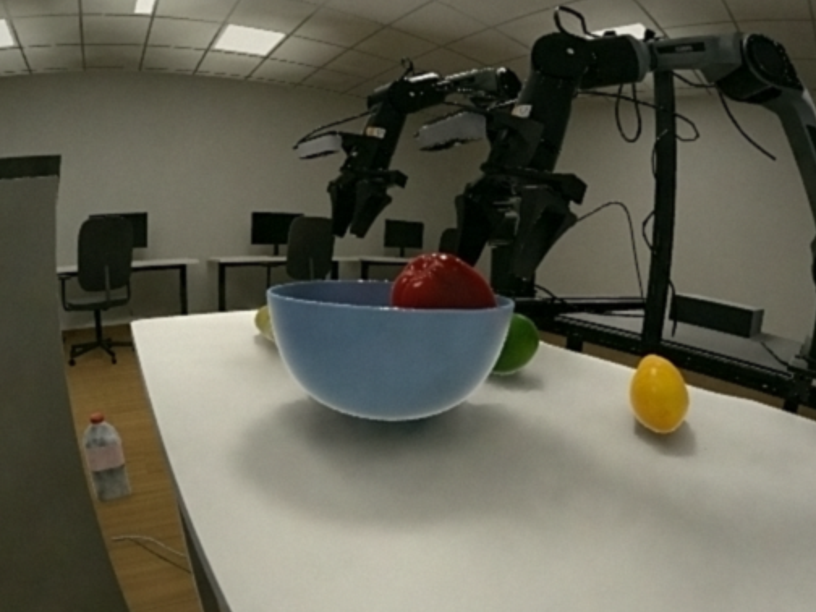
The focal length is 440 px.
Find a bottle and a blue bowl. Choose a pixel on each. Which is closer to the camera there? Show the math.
Bottle: at (106, 441), depth ~ 129.2 cm
Blue bowl: at (400, 347), depth ~ 26.9 cm
Depths: 26.9 < 129.2
Answer: blue bowl
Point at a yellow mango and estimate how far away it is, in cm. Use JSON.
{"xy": [650, 402], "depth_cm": 31.6}
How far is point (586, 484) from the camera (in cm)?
25.8
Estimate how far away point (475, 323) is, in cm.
27.8
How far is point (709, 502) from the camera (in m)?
0.23
